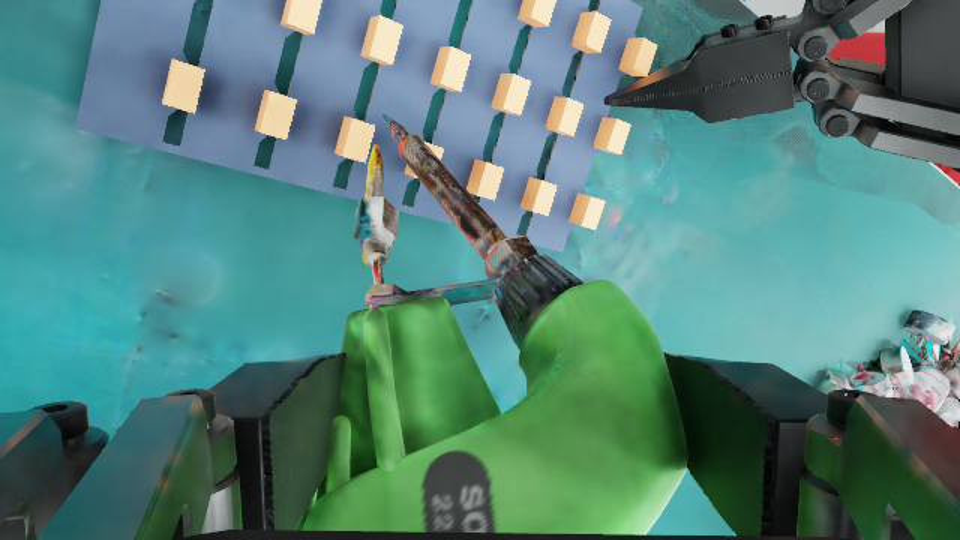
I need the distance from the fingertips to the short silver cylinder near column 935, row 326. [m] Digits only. 0.368
